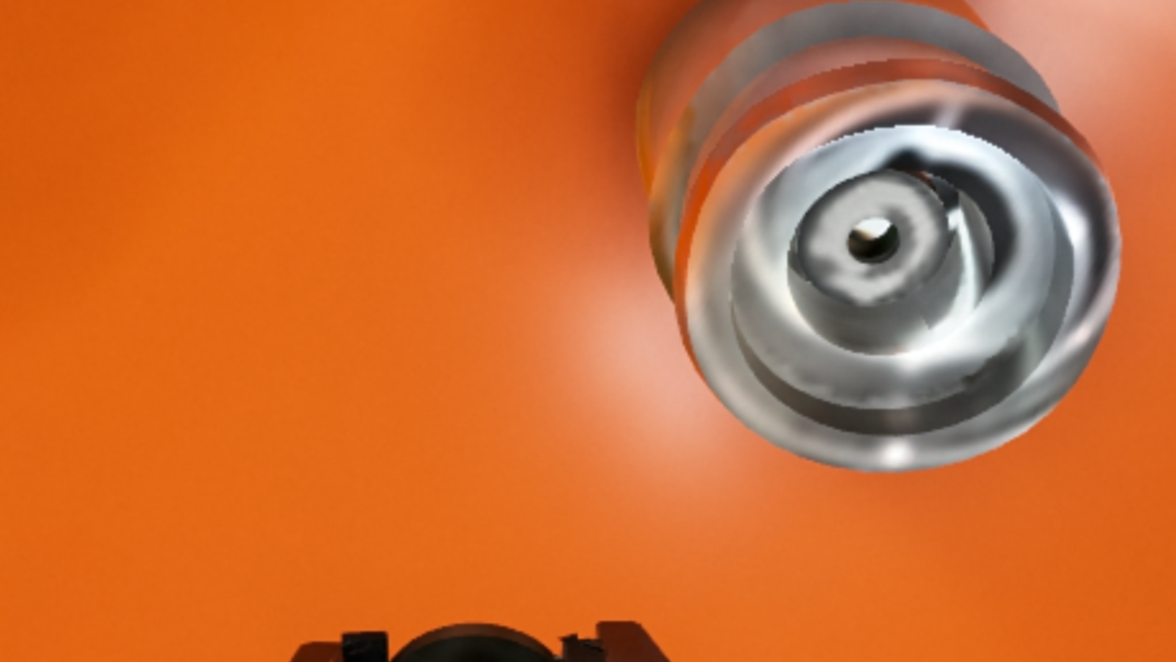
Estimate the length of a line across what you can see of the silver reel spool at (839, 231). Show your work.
Actual size ≈ 3.4 cm
Edges: (683, 344), (1045, 84)
Size in pixels = √((1045 - 683)² + (344 - 84)²) = 446 px
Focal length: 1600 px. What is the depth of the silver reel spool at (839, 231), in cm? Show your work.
Distance from the camera = focal length · actual size / size in pixels = 1600 · 3.4 / 446 = 12.2 cm
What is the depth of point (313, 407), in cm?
15.4
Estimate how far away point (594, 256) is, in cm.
14.6
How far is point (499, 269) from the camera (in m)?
0.147
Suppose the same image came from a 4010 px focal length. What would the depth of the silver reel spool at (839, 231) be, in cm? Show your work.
Distance from the camera = focal length · actual size / size in pixels = 4010 · 3.4 / 446 = 30.6 cm
